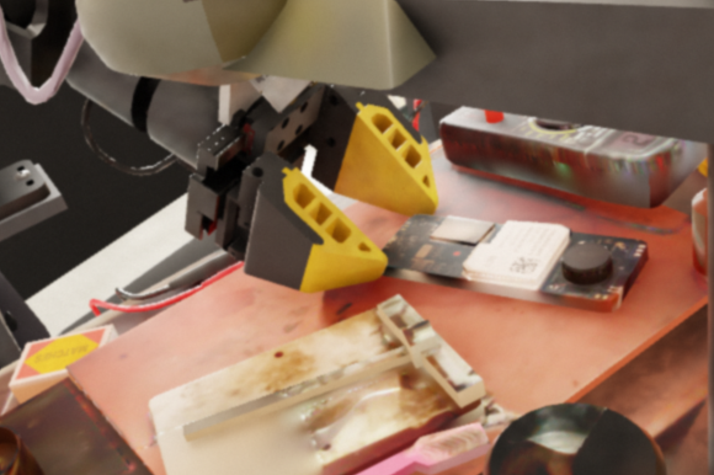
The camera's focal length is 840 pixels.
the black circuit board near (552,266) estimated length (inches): 4.7
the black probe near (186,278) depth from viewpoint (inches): 19.1
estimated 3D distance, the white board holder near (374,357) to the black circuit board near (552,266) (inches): 3.6
